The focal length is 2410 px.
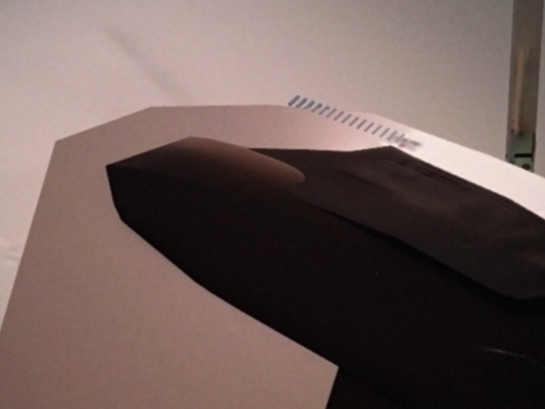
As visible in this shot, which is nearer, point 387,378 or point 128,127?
point 387,378

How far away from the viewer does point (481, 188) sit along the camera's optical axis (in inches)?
67.87

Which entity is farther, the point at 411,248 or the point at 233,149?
the point at 233,149

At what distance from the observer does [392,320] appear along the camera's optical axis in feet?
5.322

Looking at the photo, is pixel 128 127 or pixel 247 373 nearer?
pixel 247 373

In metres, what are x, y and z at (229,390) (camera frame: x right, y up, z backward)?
(-0.029, -0.124, -1.605)

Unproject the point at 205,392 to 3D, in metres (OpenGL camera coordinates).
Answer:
(-0.045, -0.125, -1.604)

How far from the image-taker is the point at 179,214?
1735 mm

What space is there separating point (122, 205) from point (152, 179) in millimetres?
30

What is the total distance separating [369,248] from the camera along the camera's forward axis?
1681mm

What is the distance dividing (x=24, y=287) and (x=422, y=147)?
1.095 feet

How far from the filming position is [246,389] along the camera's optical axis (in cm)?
160.6

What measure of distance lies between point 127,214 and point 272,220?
0.115m

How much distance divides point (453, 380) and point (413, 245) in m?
0.125

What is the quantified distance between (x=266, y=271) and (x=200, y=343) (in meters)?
0.071

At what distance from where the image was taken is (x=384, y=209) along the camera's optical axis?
67.28 inches

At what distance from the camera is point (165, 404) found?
1.595 meters

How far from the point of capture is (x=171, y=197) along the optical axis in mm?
1752

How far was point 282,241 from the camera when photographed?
1693 millimetres

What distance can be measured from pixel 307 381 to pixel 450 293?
11.7 centimetres

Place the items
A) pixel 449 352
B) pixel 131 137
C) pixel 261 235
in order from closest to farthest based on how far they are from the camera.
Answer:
pixel 449 352
pixel 261 235
pixel 131 137

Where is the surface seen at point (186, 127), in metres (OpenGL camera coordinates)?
(-0.066, 0.060, -1.860)

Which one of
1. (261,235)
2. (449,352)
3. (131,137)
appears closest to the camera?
(449,352)
